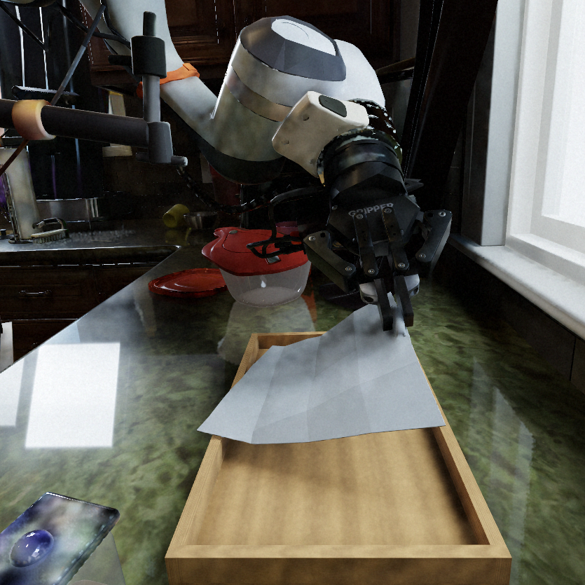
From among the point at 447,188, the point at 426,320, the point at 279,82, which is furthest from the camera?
the point at 447,188

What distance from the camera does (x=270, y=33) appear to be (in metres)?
0.417

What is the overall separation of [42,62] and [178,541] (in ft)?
6.444

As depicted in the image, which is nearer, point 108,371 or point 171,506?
point 171,506

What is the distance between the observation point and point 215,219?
1.536 m

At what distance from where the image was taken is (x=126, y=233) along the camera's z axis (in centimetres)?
151.0

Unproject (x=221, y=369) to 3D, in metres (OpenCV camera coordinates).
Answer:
(-0.079, 0.086, 0.506)

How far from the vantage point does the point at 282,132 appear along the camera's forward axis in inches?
16.38

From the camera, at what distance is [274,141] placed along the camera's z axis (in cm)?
42.7

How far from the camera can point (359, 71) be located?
1.537ft

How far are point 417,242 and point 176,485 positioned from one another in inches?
16.76

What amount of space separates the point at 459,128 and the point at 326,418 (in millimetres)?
383

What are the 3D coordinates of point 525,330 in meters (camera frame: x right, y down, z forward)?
(0.281, 0.045, 0.535)

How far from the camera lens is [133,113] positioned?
5.759 ft

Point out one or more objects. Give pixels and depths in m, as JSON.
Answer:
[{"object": "wooden tray wall", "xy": [455, 565], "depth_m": 0.232}, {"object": "paper", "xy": [375, 394], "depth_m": 0.305}]

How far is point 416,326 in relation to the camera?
0.598 m

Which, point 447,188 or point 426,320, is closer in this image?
point 426,320

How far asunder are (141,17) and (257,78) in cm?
17.2
